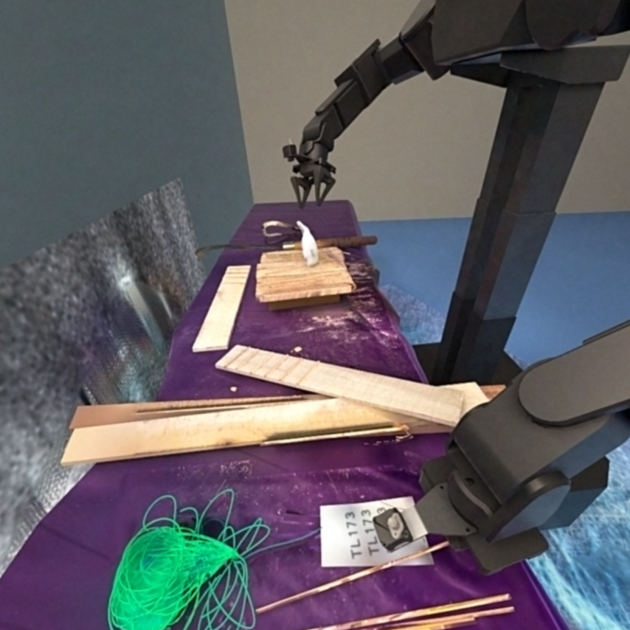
Depth of the green cord coil at pixel (166, 564) from the viewer, in centimeters?
30.6
What's the z-distance of the pale wooden board at pixel (413, 395) from the camera, in centimeters?
48.5
Straight-line distance, the green cord coil at pixel (166, 564) to the low wooden platform at pixel (287, 300), in centimeters?
57.9
How far is point (374, 389) located from the pale wooden board at pixel (413, 395), in centimeters?
6.1
The low wooden platform at pixel (287, 300) or point (374, 389): which one is nearer the camera?
point (374, 389)
